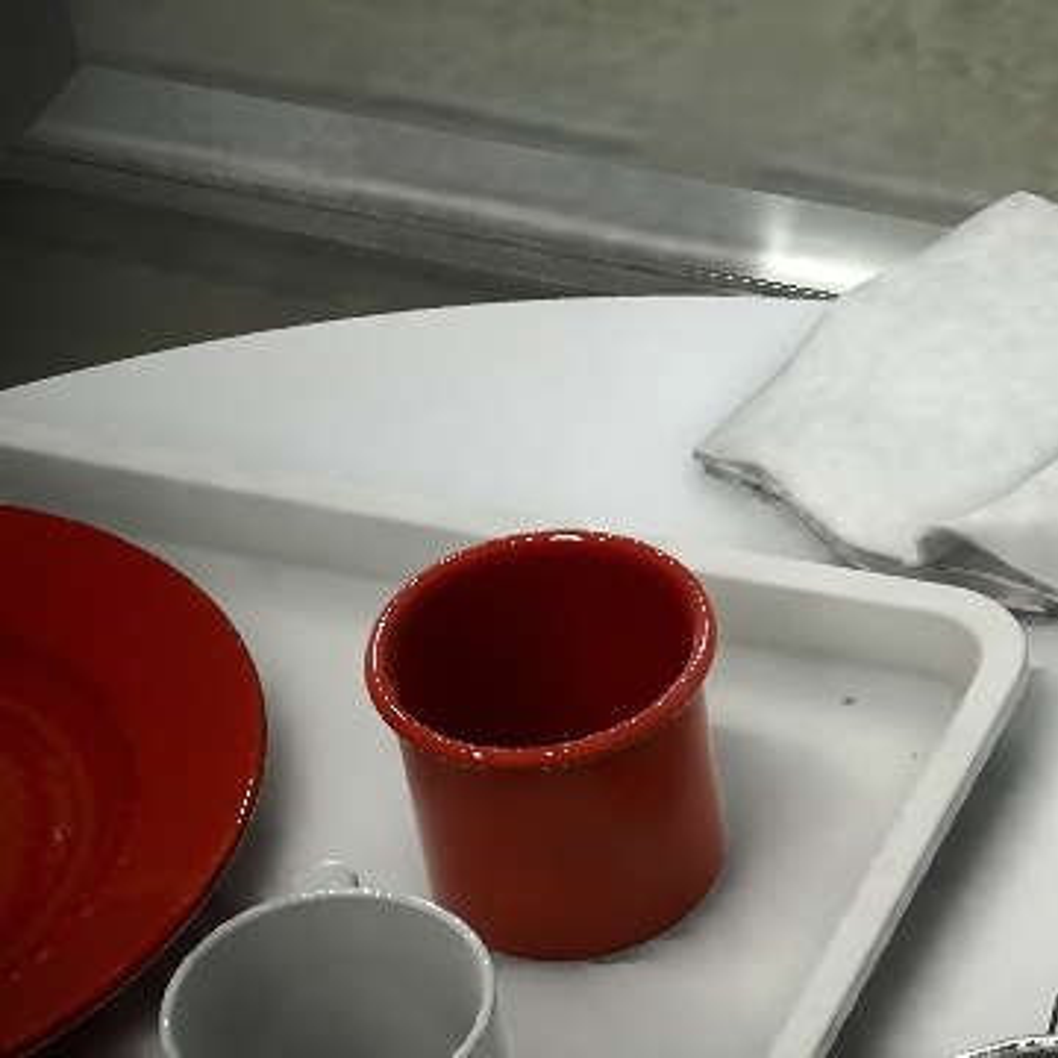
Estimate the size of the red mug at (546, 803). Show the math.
Physical size ≈ 11.4 cm
Edges: (535, 532), (553, 963)
Size in pixels = sqrt((553 - 535)^2 + (963 - 532)^2) = 431 px
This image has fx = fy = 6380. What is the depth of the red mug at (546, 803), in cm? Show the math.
Depth = focal length * physical size / size in pixels = 6380 * 11.4 / 431 = 168.8 cm
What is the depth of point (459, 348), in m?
1.892
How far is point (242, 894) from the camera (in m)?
1.706
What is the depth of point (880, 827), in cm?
170.3
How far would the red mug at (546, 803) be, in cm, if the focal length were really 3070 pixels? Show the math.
Depth = focal length * physical size / size in pixels = 3070 * 11.4 / 431 = 81.2 cm
